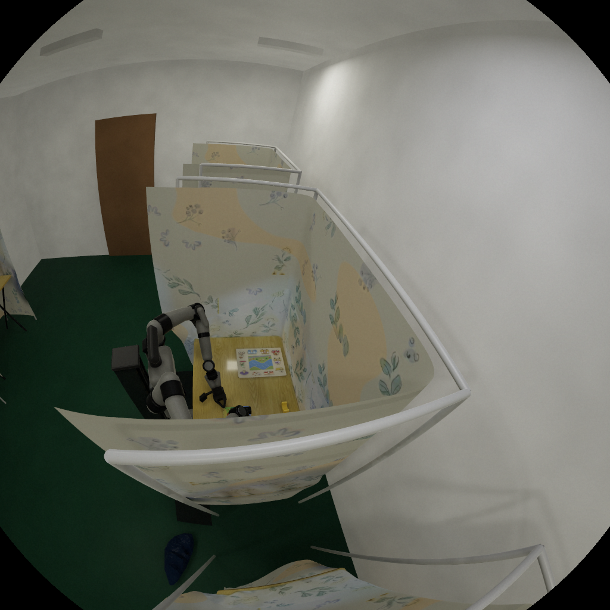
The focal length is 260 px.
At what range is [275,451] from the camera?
0.291 m

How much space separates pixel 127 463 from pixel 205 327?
107.2 centimetres

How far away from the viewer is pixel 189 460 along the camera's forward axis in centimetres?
25.3

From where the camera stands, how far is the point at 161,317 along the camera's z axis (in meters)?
1.034

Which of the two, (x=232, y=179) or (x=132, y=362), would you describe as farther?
(x=232, y=179)

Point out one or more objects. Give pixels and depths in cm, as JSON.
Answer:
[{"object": "cream vehicle puzzle board", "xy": [263, 364], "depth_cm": 158.3}]

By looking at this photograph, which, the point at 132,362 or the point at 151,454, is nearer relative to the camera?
the point at 151,454

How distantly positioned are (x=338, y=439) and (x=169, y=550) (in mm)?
1833

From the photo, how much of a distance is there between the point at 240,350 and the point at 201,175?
3.667 feet

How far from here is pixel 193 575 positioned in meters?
0.535

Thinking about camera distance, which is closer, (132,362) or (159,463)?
(159,463)

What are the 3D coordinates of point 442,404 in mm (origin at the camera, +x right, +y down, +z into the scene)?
(244, 176, 392)

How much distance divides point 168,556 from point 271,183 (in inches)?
91.67

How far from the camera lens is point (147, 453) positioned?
0.242 meters

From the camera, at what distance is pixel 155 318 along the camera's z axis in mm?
1020

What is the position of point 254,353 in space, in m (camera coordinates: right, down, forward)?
(-0.327, 0.312, 1.628)

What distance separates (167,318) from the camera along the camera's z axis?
104.8cm

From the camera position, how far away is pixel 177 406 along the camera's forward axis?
792mm
